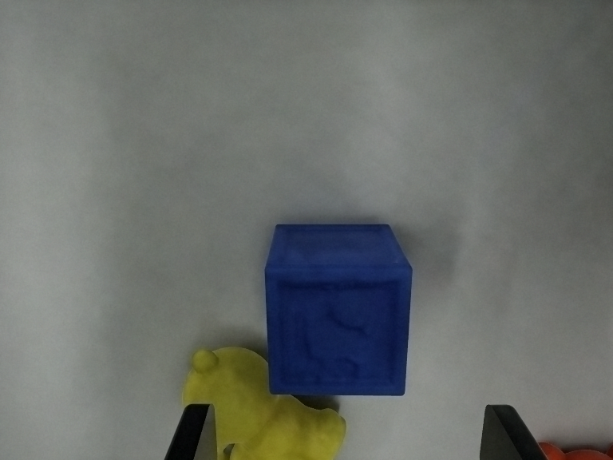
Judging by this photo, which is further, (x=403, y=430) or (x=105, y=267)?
(x=403, y=430)

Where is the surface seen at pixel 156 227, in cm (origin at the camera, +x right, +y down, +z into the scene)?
(-7.0, -0.1, 22.1)

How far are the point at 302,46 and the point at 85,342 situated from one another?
17.8cm

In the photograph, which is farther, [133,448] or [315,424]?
[133,448]

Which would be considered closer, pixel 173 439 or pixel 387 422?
pixel 173 439

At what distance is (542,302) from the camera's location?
23.1cm

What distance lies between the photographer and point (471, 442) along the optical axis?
0.26 metres

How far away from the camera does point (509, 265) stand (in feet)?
0.74

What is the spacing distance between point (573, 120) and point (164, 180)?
182 mm

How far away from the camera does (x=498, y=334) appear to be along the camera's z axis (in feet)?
0.77

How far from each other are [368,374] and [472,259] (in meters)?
0.08

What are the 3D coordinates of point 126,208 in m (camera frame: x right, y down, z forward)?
(-0.083, -0.010, 0.218)

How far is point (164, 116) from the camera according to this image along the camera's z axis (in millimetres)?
206

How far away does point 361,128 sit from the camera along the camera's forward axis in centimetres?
20.6

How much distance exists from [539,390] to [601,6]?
182mm

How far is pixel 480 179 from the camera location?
0.21 metres

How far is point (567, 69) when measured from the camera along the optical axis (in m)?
0.20
